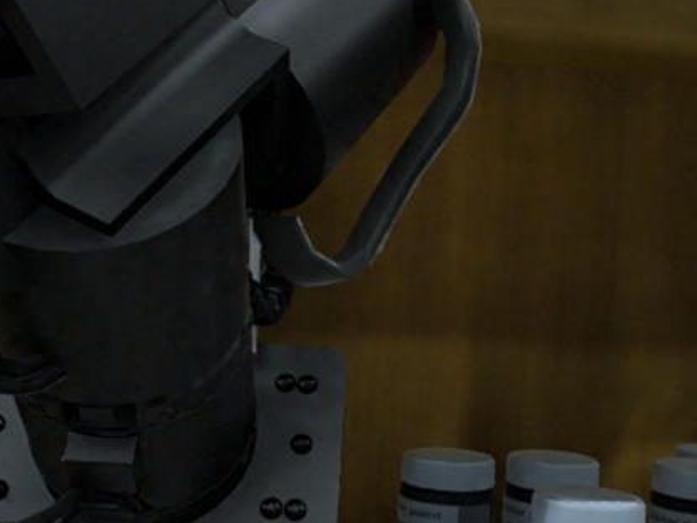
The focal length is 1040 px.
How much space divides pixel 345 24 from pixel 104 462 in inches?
4.24

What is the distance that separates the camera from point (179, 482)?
0.242 metres

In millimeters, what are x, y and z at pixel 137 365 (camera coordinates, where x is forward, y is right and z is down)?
(204, -41, 20)

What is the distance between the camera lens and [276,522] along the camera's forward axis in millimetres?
259

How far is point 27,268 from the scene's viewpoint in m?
0.182

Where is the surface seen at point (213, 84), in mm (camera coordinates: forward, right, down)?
(203, -27, -35)

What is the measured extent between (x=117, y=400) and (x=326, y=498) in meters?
0.073

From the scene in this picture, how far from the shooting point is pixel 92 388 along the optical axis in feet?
0.683

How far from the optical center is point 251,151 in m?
0.231

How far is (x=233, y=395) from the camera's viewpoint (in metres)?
0.236

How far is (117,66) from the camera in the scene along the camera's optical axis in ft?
0.544

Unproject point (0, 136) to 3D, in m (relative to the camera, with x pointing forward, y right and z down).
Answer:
(0.178, -0.060, -0.022)

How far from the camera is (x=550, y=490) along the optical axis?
445 mm

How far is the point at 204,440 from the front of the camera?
23.6 centimetres

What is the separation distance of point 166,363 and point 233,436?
0.046m
